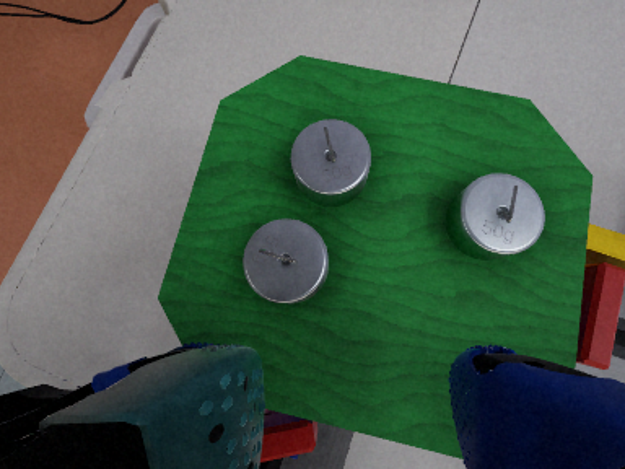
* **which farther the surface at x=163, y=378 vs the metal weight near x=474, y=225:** metal weight near x=474, y=225
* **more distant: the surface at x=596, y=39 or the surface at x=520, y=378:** surface at x=596, y=39
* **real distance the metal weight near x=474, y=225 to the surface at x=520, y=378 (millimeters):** 59
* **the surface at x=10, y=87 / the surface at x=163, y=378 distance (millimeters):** 732
